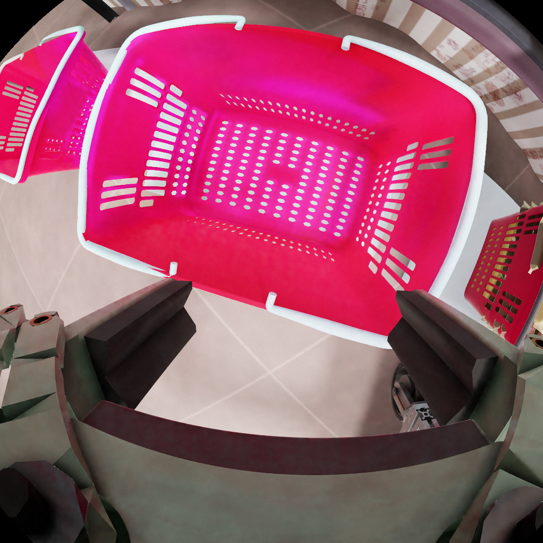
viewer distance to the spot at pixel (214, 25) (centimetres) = 13.9
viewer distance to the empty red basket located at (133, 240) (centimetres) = 24.5
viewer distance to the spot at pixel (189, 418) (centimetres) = 63.7
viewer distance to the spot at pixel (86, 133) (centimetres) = 17.3
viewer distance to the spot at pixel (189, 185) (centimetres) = 37.5
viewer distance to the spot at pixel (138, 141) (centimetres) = 24.1
